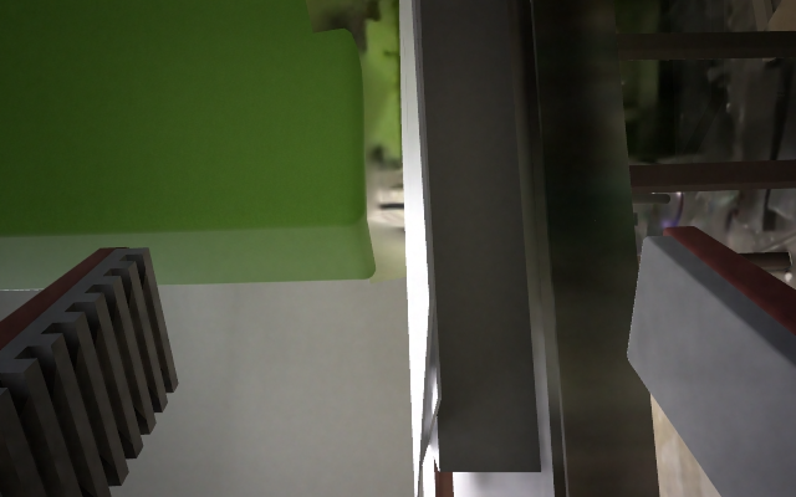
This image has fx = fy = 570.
**Question:** Relative to the claw's center line in the wrist camera, how far up or down is the spot at 443,8 in cm? Round it.
**Answer:** In the end effector frame, the vertical misalignment between the approach axis and the spot at 443,8 is 4 centimetres up.

**Question:** how much to nudge the hand left or right for the spot at 494,332
Answer in cm. Round it.
**Answer:** The TCP must translate sideways to align with the spot at 494,332, by 3 centimetres right.

**Question:** how far should the hand go to the side and up or down to be in front of the spot at 443,467
Answer in cm. Round it.
**Answer:** The end effector points straight at the spot at 443,467 after shifting 1 centimetre right and 8 centimetres down.

**Question:** Would the spot at 443,8 remain out ahead of the end effector after it moves 22 centimetres forward? Yes or no?
**Answer:** No

**Question:** Test item: indicate whether the spot at 443,8 is located left or right of the gripper.
**Answer:** To line up with the spot at 443,8, the gripper must shift right.

